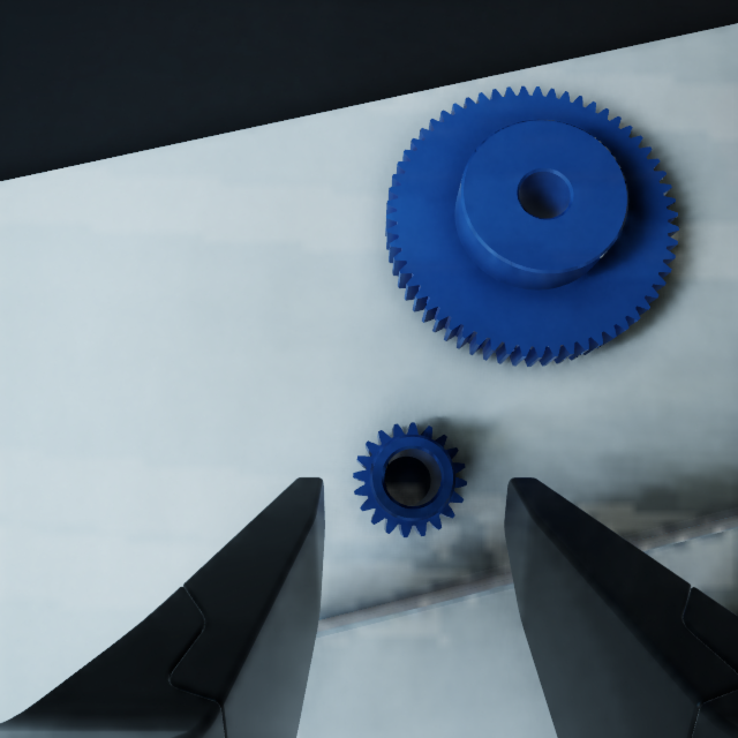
* **distance camera to the surface at (158, 450) (mm):** 139
* **the surface at (66, 85) distance from the surface at (331, 427) (mm):** 111
* **the surface at (665, 334) z distance from camera (mm):** 143
* **the surface at (305, 354) depth (mm):** 143
